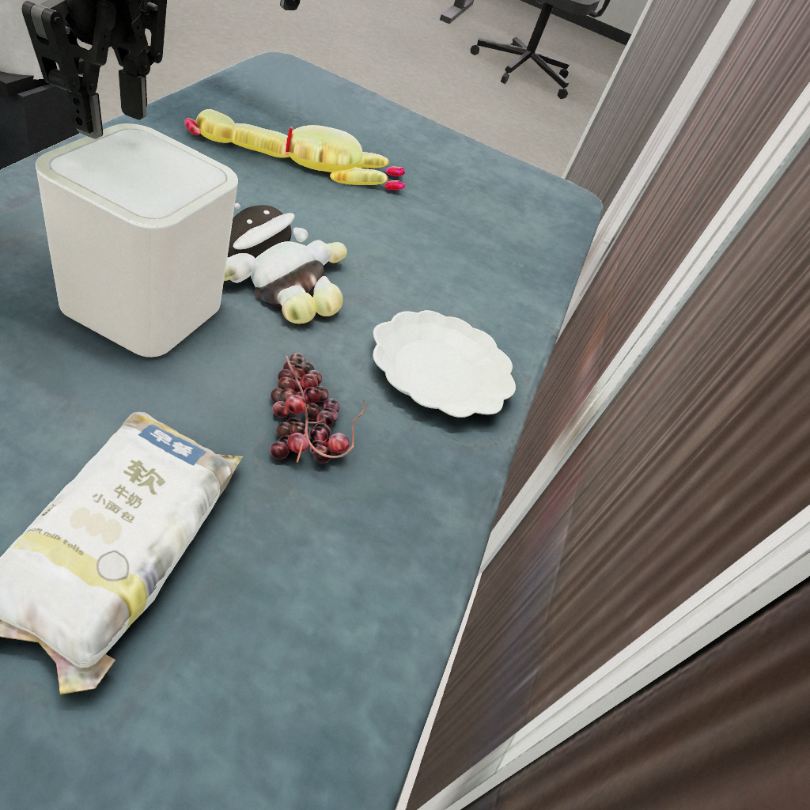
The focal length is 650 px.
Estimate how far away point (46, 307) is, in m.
0.672
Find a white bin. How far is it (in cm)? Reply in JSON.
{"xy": [117, 226], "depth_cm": 55.6}
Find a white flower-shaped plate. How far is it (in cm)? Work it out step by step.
Location: (424, 372)
Opposite edges: (374, 340), (515, 387)
Size in pixels = √((515 − 374)² + (387 − 340)²) = 149 px
Physical size ≈ 17.1 cm
Depth = focal length × physical size ÷ size in pixels = 650 × 17.1 ÷ 149 = 74.6 cm
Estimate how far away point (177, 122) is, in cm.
99.3
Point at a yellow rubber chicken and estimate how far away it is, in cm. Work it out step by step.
Location: (312, 149)
Opposite edges: (202, 110), (373, 167)
Size in pixels = √((373 − 202)² + (167 − 110)²) = 180 px
Physical size ≈ 26.6 cm
Depth = focal length × physical size ÷ size in pixels = 650 × 26.6 ÷ 180 = 96.1 cm
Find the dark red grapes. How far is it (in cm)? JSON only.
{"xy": [300, 376], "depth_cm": 68.5}
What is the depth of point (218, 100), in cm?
107.7
